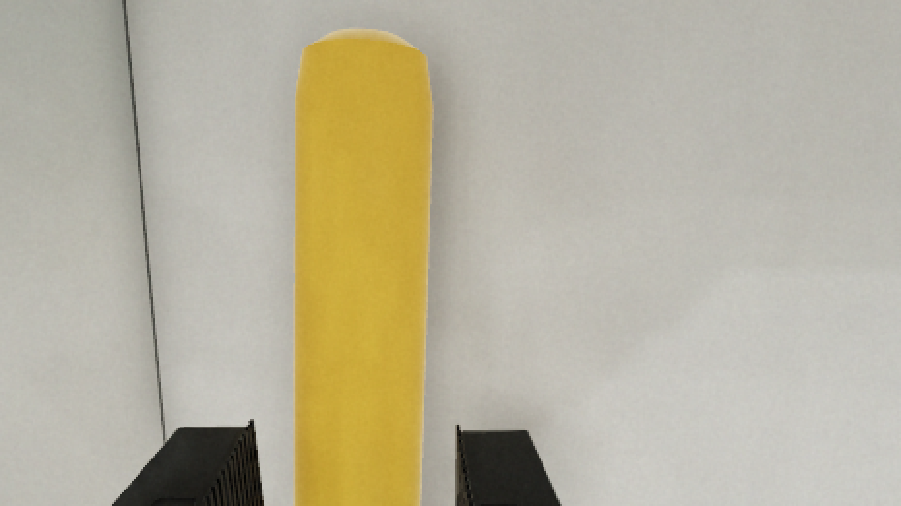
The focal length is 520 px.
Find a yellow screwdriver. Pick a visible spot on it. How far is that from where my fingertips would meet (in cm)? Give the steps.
Where the fingertips would meet: pixel (359, 466), depth: about 7.0 cm
Yellow screwdriver: pixel (353, 92), depth: about 6.0 cm
Forward = object depth - fingertip depth = 6.0 - 7.0 = -1.0 cm
Right of the fingertips: about 0.0 cm
Down from the fingertips: about -4.6 cm
Straight-line distance = sqrt(forward^2 + right^2 + down^2) = sqrt((-1.0)^2 + 0.0^2 + (-4.6)^2) = 4.7 cm
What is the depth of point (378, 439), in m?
0.067
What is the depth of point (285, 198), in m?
0.090
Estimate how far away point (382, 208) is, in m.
0.063
